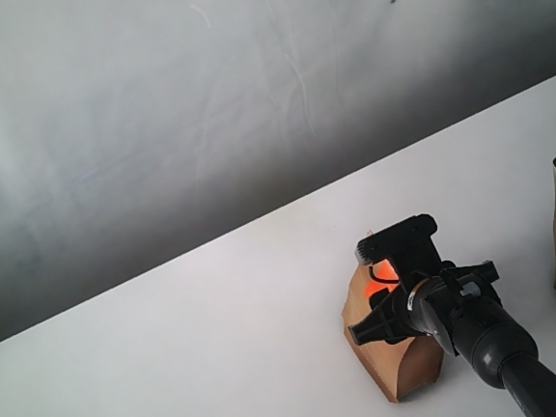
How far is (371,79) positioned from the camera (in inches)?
86.31

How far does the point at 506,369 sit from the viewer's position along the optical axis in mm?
1494

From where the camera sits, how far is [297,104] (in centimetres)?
216.8

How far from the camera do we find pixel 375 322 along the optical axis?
68.30 inches

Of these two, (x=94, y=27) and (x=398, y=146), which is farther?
(x=398, y=146)

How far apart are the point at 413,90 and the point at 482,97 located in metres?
0.126

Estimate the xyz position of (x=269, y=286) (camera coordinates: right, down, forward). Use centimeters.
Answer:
(-1.0, 9.1, 203.2)

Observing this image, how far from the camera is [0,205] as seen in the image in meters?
2.076

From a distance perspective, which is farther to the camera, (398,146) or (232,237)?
(398,146)

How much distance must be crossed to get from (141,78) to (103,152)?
0.398ft

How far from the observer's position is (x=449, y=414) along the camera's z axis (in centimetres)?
190.8

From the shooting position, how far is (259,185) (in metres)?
2.265

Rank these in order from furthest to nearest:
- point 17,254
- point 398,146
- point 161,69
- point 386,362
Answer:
point 398,146 > point 17,254 > point 161,69 > point 386,362

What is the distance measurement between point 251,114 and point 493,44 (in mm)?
342

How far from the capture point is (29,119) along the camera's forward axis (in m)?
1.978

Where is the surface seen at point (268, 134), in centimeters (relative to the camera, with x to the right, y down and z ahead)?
(-1.2, -9.3, 219.0)

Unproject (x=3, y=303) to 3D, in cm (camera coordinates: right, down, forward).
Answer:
(-35.2, 12.2, 222.4)

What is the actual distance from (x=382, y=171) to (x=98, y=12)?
0.419 m

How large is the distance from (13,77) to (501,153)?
59.6cm

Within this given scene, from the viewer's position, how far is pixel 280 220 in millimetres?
2083

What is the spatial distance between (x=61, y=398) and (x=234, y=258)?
0.263 metres

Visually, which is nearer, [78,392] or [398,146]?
[78,392]

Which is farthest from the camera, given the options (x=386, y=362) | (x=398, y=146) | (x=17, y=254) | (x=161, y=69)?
(x=398, y=146)
